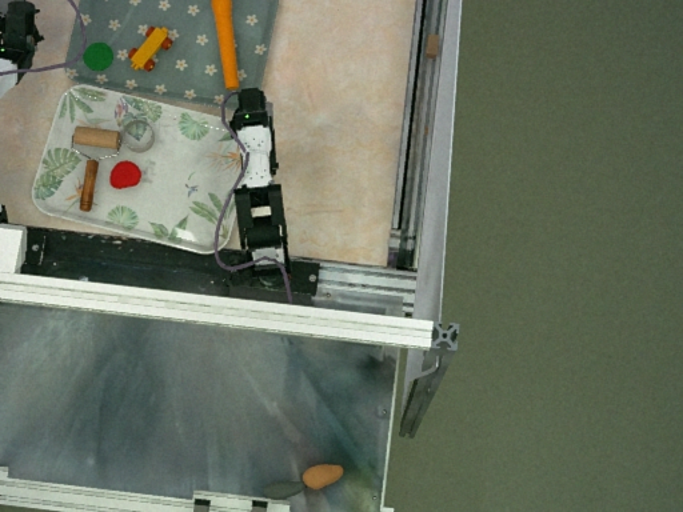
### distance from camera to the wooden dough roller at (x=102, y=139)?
3.11m from the camera.

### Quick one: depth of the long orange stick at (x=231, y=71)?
Depth: 3.14m.

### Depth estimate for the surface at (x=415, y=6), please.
About 3.24m from the camera.

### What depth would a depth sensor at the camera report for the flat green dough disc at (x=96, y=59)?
About 3.18m.

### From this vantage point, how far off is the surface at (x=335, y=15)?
Maybe 3.21m.

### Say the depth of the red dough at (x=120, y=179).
Around 3.11m.

